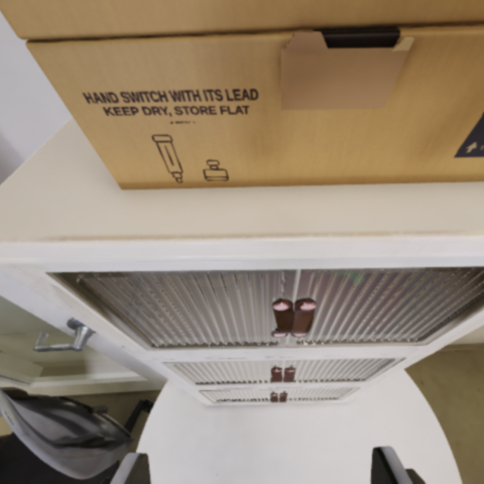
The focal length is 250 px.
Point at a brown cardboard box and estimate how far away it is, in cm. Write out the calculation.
Pixel: (368, 111)
Endpoints: (307, 29), (313, 185)
Span in pixels = √((313 − 307)² + (185 − 29)²) = 156 px
Actual span ≈ 9.6 cm
Depth = focal length × actual span ÷ span in pixels = 250 × 9.6 ÷ 156 = 15.4 cm
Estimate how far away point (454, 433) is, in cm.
132.7
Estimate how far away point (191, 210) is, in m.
0.178
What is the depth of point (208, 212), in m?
0.177
